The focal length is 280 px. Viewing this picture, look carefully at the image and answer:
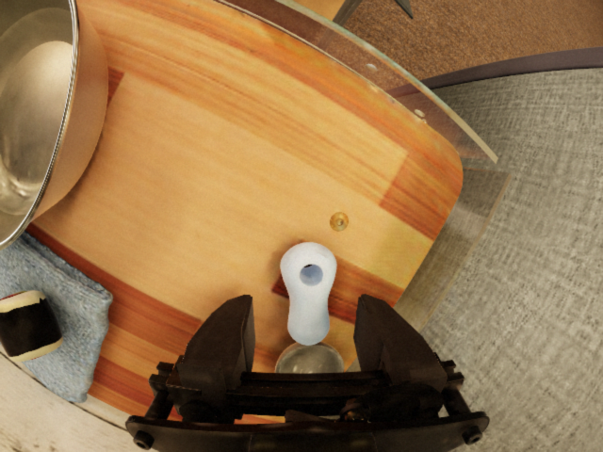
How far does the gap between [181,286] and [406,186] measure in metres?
0.116

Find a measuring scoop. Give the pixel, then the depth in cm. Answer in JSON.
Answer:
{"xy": [315, 295], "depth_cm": 11.0}

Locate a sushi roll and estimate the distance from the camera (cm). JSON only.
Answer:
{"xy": [27, 325], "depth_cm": 7.8}

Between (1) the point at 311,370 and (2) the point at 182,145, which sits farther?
(1) the point at 311,370

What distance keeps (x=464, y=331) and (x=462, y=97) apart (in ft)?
0.632

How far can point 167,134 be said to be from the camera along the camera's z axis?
10.4cm

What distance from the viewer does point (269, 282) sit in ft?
0.419

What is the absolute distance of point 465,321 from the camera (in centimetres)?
12.9

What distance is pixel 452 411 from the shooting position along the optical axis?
0.198 ft

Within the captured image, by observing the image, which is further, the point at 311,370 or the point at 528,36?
the point at 528,36

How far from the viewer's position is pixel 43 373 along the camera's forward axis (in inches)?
4.20

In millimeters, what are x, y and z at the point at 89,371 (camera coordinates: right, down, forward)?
(-122, 84, 115)

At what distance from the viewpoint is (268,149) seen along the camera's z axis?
113 millimetres

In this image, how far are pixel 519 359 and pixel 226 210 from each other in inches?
5.88

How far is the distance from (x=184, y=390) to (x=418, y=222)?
123 millimetres

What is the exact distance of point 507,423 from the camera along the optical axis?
0.259ft

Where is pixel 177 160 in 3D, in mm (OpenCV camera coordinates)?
(-52, -27, 108)

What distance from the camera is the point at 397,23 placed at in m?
0.575
